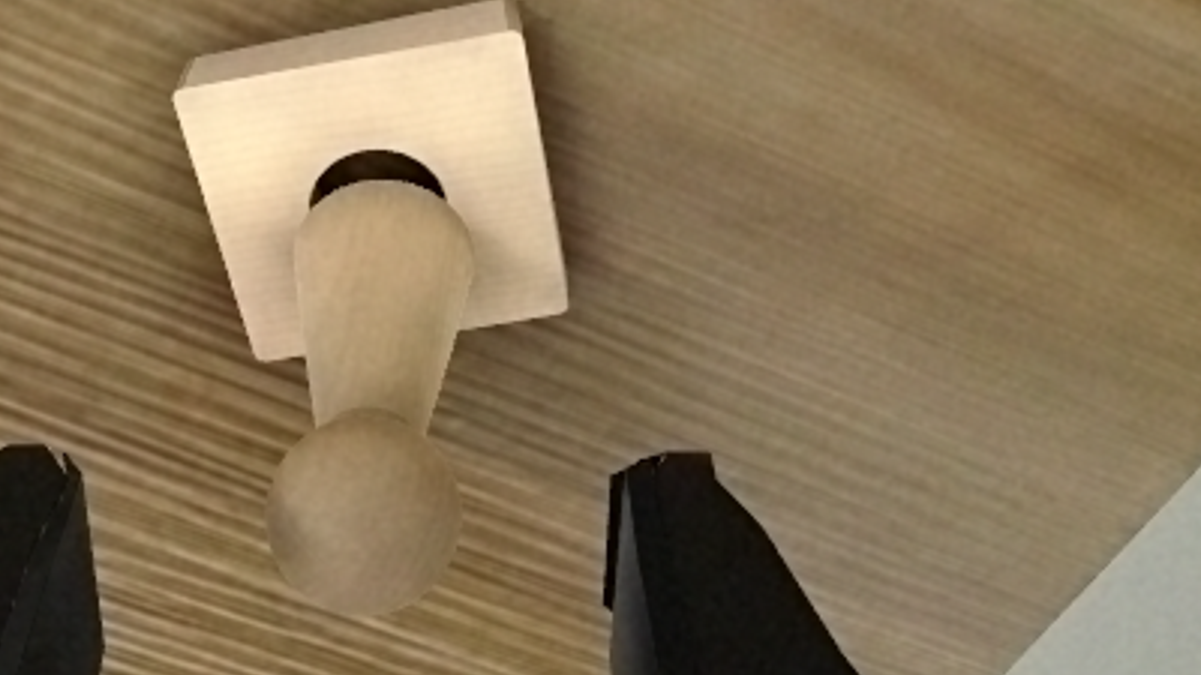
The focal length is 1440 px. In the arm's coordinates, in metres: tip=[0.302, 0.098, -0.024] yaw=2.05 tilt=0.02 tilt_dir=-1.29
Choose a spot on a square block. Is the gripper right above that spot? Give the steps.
Square block: pixel (247, 178)
Where the gripper would land: (381, 251)
Offset right in the picture ≈ -0.017 m
Offset up in the picture ≈ 0.011 m
Picture right, in the arm's axes = (cos(yaw), sin(yaw)) = (cos(2.05), sin(2.05)) = (-0.461, 0.887)
Picture up, in the arm's axes = (-sin(yaw), cos(yaw)) = (-0.887, -0.461)
Move = offset right × picture right + offset up × picture up = -0.017 × (-0.461, 0.887) + 0.011 × (-0.887, -0.461) = (-0.002, -0.020) m
Goal = tip + move = (0.302, 0.098) + (-0.002, -0.020) = (0.300, 0.078) m
Distance to move = √((-0.002)² + (-0.020)²) = 0.02010 m
Lined up (within 0.02 m)? 0.02010 ≥ 0.02, so no
